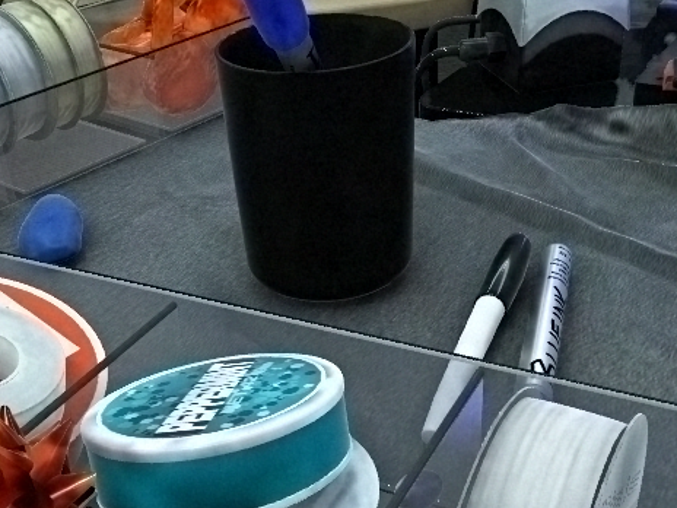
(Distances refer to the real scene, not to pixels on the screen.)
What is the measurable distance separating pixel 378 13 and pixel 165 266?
1.668ft

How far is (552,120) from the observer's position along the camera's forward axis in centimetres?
56.0

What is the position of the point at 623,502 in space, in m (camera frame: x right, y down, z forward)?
(0.069, 0.060, 0.218)

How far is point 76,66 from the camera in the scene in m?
0.58

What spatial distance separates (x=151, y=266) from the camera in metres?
0.46

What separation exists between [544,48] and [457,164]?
0.434 feet

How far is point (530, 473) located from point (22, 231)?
353 millimetres

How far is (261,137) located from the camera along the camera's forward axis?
0.38m

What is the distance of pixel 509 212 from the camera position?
0.48m

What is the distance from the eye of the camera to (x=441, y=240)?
463 millimetres

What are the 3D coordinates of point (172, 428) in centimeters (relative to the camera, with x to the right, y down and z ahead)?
(-4.4, 4.7, 24.5)

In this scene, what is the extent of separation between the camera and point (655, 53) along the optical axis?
693mm

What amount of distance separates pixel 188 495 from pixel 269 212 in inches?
7.00

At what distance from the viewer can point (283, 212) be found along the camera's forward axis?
39.0 centimetres
